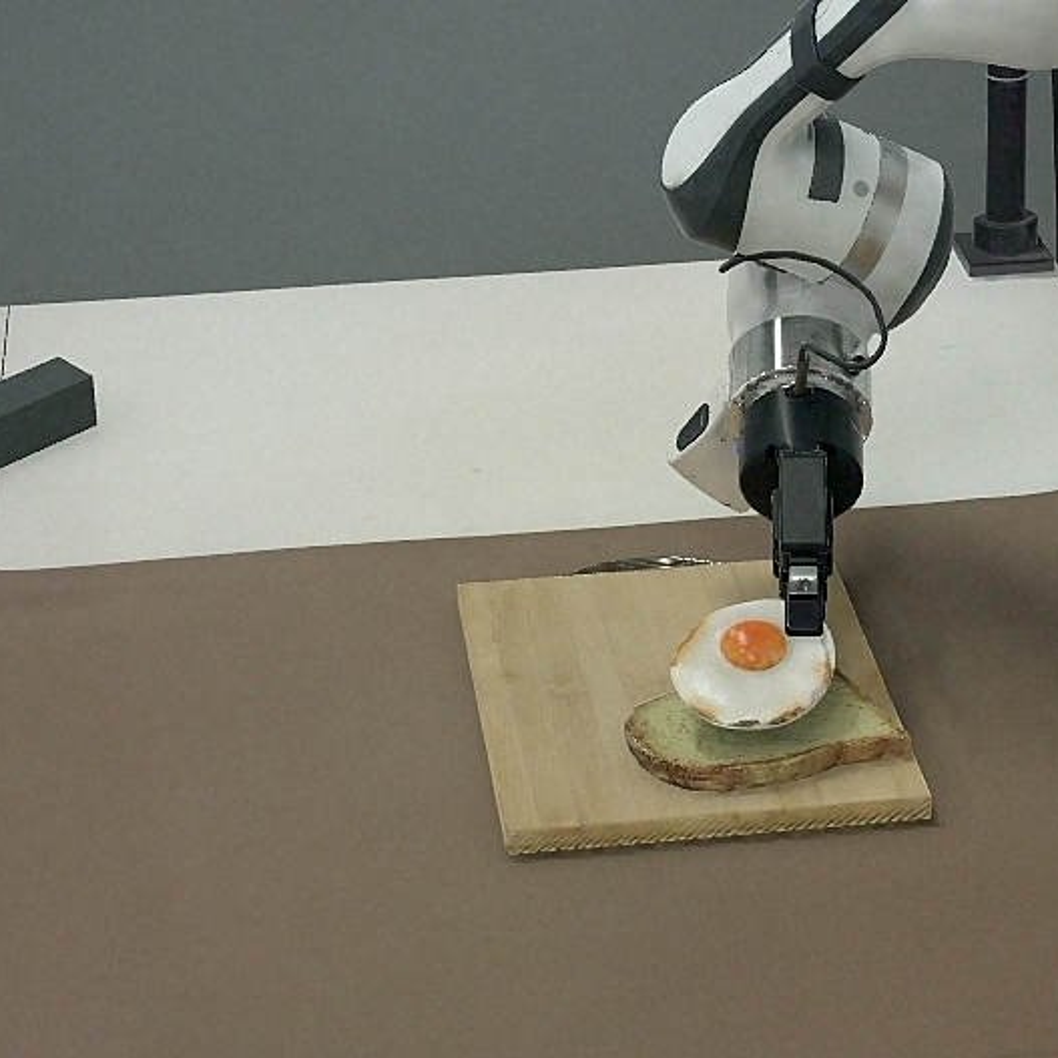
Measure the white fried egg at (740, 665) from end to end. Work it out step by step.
Real size ≈ 9.3 cm
Edges: (670, 665), (834, 665)
Size in pixels = 834 - 670 = 164 px
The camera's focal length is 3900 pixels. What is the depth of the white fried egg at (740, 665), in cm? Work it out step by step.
Distance = focal length × real size / size in pixels = 3900 × 9.3 / 164 = 221.2 cm
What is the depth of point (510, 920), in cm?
209.1
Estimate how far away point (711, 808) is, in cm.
217.0
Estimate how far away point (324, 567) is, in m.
2.505
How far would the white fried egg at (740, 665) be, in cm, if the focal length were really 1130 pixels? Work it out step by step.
Distance = focal length × real size / size in pixels = 1130 × 9.3 / 164 = 64.1 cm
